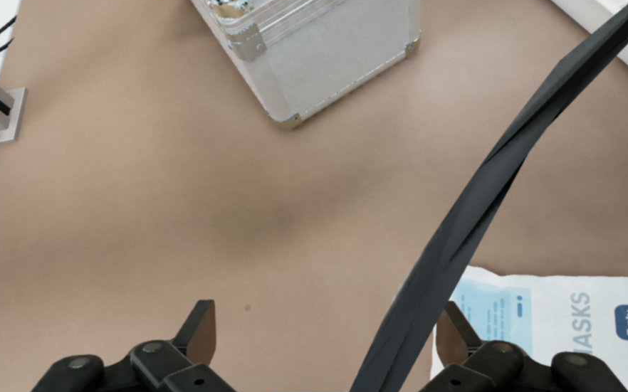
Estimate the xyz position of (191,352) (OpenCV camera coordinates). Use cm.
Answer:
(-3.9, 5.0, 14.7)

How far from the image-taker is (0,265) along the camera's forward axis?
0.432 metres

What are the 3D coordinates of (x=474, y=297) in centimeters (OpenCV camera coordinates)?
(11.3, 7.2, 32.2)

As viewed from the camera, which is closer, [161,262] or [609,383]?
[609,383]

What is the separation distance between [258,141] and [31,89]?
0.936ft

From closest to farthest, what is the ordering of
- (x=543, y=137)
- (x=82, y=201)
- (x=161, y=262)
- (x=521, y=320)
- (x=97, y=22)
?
1. (x=521, y=320)
2. (x=543, y=137)
3. (x=161, y=262)
4. (x=82, y=201)
5. (x=97, y=22)

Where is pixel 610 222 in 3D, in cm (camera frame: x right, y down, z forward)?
(21.7, 1.9, 33.3)

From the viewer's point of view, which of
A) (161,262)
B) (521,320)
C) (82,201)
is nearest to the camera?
(521,320)

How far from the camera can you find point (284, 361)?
342 millimetres

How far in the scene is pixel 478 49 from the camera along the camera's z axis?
419 millimetres

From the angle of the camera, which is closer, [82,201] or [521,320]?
[521,320]

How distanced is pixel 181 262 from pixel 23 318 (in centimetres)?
14.8

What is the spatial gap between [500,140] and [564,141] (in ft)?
1.150

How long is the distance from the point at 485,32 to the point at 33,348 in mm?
483

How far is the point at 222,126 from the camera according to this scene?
44.4 cm

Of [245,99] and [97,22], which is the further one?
[97,22]

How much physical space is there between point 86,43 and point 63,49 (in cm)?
3.0

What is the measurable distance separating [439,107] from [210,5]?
0.685 feet

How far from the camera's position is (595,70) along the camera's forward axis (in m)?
0.066

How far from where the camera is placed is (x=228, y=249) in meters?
0.389

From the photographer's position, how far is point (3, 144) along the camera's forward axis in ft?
1.620

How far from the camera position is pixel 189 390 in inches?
4.23

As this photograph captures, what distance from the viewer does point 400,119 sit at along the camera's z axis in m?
0.406
